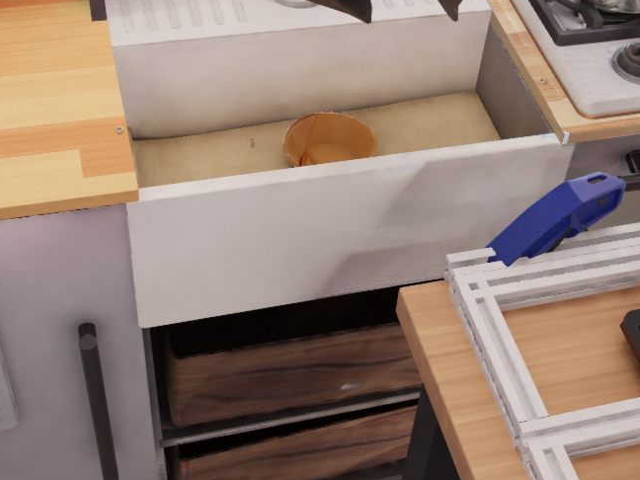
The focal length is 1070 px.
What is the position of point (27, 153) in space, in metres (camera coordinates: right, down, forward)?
(-0.206, -0.061, 0.763)

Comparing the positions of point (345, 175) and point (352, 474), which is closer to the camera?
point (345, 175)

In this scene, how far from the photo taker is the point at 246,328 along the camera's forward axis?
1097 mm

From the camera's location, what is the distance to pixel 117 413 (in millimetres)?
946

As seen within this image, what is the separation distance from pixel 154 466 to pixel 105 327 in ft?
0.736

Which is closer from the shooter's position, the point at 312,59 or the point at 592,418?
the point at 592,418

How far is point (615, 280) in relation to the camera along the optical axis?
0.705 m

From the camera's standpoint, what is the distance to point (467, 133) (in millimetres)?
939

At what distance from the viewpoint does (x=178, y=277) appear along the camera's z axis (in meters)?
0.826

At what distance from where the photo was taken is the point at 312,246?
83.8 cm

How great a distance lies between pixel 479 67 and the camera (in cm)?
96.0

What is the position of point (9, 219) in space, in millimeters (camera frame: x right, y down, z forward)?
(-213, -14, 744)

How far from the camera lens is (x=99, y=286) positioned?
818 millimetres

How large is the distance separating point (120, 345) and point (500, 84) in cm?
38.8

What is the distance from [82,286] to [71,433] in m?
0.196

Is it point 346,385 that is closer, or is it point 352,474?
point 346,385

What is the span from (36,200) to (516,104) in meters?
0.399
